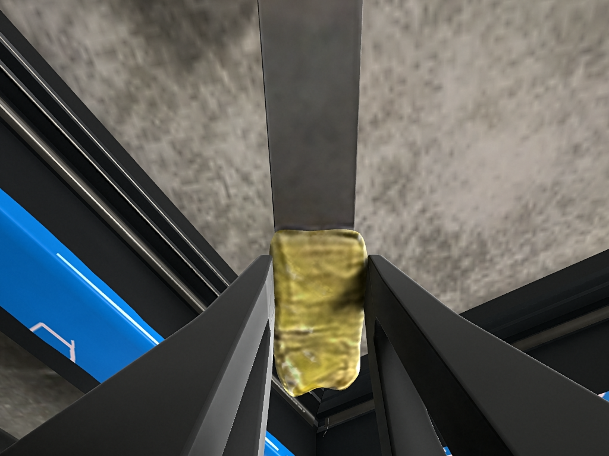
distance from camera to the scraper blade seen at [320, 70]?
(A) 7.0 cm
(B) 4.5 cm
(A) 7.0 cm

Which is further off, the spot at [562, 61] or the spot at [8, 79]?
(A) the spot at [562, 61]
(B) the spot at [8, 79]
(A) the spot at [562, 61]

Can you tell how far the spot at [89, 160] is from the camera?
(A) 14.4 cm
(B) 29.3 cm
(A) 14.4 cm

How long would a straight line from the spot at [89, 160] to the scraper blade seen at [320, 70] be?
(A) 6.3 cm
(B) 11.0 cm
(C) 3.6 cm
(B) 11.0 cm

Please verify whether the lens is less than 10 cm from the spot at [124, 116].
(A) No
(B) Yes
(A) No

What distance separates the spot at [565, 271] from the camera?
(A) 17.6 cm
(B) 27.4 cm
(A) 17.6 cm

